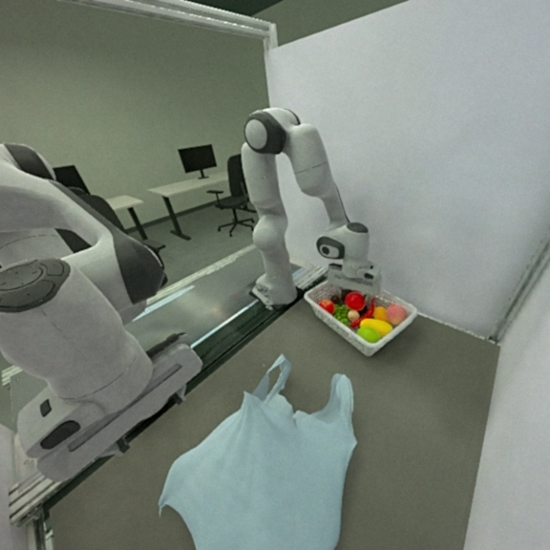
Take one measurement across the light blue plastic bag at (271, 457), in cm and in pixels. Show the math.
Real size ≈ 34.0 cm
Endpoints: (199, 444), (345, 472)
Size in pixels = sqrt((345 - 199)^2 + (472 - 444)^2) = 149 px
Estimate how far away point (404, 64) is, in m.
0.661
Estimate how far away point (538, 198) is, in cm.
60.9
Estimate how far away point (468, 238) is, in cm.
75.5
